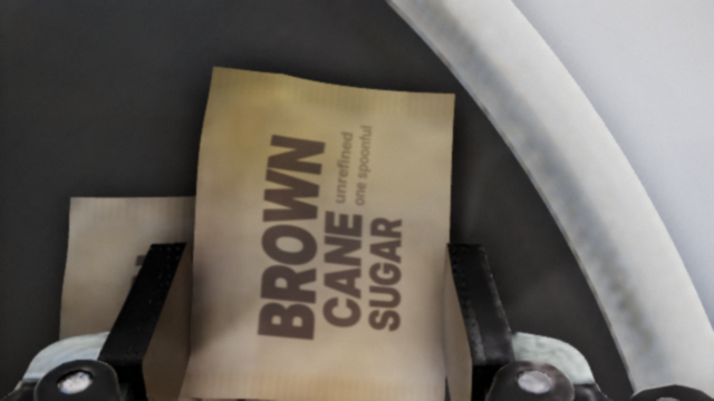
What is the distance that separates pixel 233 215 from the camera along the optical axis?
16.5 cm

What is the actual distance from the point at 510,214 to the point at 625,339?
0.03 metres

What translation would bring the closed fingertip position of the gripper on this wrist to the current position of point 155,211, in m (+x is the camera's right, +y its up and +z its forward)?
(-0.034, 0.013, 0.005)

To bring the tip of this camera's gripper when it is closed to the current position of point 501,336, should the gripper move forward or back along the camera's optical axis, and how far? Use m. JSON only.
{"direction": "back", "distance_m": 0.034}

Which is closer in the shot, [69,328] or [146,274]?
[146,274]

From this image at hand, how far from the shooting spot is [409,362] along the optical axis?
16.5 centimetres

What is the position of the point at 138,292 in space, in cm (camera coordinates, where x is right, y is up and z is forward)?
(-3.8, -1.6, 14.5)

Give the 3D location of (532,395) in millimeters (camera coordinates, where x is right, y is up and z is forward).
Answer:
(25, -28, 118)

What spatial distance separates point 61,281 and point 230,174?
4.5 centimetres

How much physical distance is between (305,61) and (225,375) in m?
0.07

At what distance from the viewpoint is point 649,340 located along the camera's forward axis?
0.16 meters

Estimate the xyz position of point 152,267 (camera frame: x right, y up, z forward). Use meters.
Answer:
(-0.037, -0.012, 0.152)

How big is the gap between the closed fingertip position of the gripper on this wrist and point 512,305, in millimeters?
40

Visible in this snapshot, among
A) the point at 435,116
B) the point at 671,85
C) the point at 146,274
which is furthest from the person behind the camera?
the point at 671,85

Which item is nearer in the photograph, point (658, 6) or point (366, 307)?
point (366, 307)

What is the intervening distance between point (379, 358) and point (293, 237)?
0.095 ft

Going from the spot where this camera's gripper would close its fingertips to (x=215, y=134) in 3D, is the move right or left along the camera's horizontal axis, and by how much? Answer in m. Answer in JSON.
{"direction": "left", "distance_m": 0.020}

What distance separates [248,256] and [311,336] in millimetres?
20

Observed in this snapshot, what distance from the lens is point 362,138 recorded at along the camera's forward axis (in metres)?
0.17

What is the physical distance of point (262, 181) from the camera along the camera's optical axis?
0.539 feet

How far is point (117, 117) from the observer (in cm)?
18.0

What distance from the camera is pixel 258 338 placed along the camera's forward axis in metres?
0.16

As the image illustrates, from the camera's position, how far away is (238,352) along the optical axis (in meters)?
0.16

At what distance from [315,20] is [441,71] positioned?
0.03m

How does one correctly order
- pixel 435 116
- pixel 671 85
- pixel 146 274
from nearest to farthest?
pixel 146 274 < pixel 435 116 < pixel 671 85

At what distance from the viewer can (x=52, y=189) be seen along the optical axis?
0.18 metres
